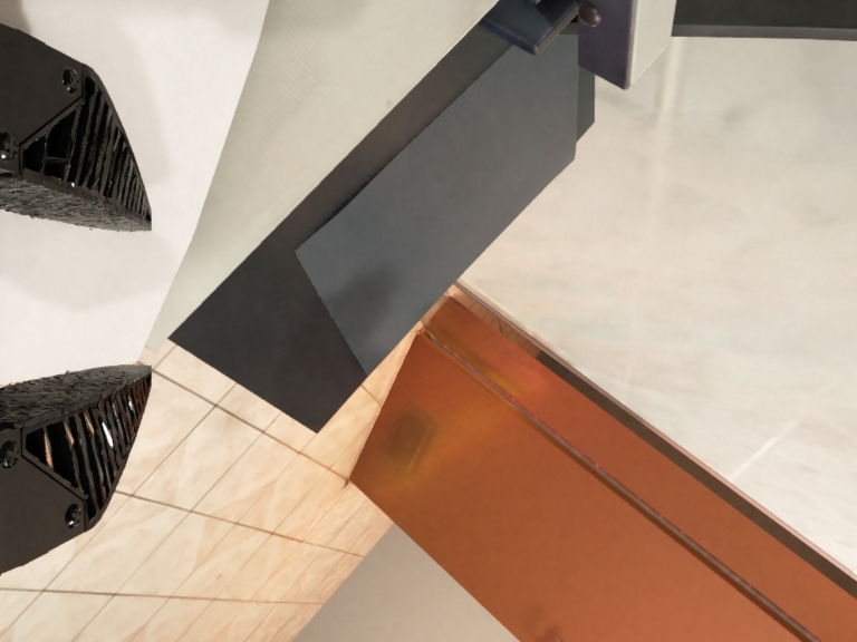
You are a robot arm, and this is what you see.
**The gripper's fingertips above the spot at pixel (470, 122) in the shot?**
no

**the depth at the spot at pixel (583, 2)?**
roughly 284 millimetres

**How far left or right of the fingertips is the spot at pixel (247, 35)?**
18 millimetres to the right

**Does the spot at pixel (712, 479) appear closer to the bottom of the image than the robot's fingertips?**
yes

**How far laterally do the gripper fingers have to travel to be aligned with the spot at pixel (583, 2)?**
129 millimetres to the right

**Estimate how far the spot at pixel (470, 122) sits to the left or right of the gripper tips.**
81 millimetres to the right

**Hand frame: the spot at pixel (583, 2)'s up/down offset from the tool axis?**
114 millimetres up

